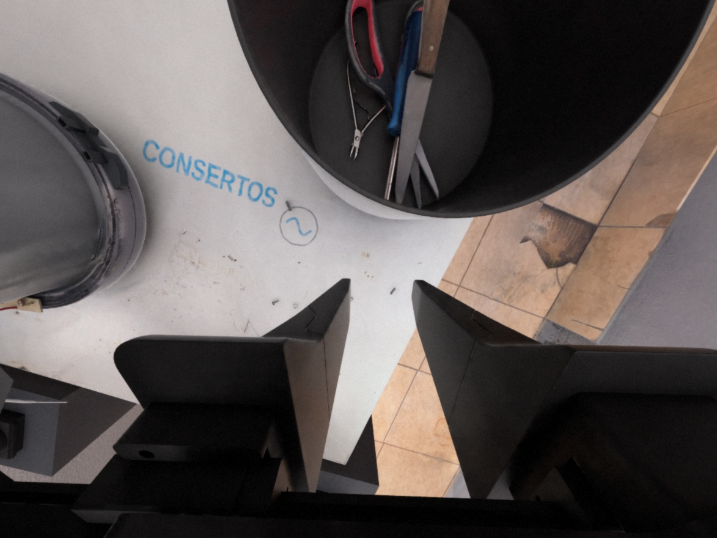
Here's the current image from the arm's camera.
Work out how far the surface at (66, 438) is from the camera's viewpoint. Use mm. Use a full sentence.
From the lens, the surface at (66, 438) is about 324 mm away.
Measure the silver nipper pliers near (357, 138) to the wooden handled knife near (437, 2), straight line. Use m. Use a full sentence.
The estimated distance from the wooden handled knife near (437, 2) to the silver nipper pliers near (357, 138) is 0.106 m.
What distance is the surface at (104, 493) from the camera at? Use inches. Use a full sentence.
The z-distance from the camera to the surface at (104, 493) is 1.3 in.
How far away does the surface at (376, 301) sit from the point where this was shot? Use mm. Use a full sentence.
Measured from the camera, the surface at (376, 301) is 282 mm away.
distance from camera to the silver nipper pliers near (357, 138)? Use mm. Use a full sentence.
From the viewpoint of this photo, the silver nipper pliers near (357, 138) is 238 mm away.
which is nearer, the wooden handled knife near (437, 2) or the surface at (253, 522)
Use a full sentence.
Out of the wooden handled knife near (437, 2) and the surface at (253, 522), closest to the camera is the surface at (253, 522).
